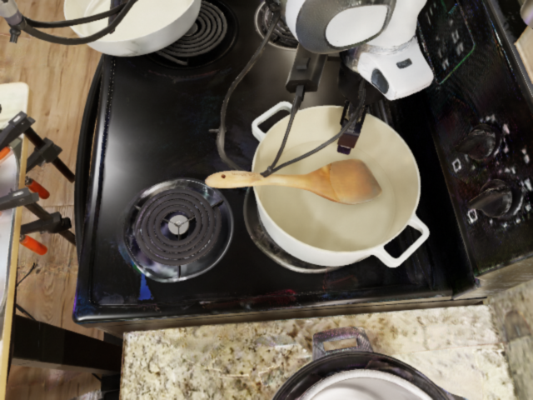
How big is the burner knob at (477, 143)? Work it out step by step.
Real size ≈ 4.1 cm
Edge pixels: (468, 154), (493, 128)
Size in the image = √((493 − 468)² + (154 − 128)²) = 36 px
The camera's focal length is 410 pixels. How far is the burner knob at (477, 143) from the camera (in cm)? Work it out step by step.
Distance from the camera = focal length × real size / size in the image = 410 × 4.1 / 36 = 46.7 cm
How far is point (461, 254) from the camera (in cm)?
59.8
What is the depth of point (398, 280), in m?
0.65
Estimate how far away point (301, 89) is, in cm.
53.0
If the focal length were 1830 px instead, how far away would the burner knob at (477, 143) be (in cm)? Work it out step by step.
Distance from the camera = focal length × real size / size in the image = 1830 × 4.1 / 36 = 208.4 cm
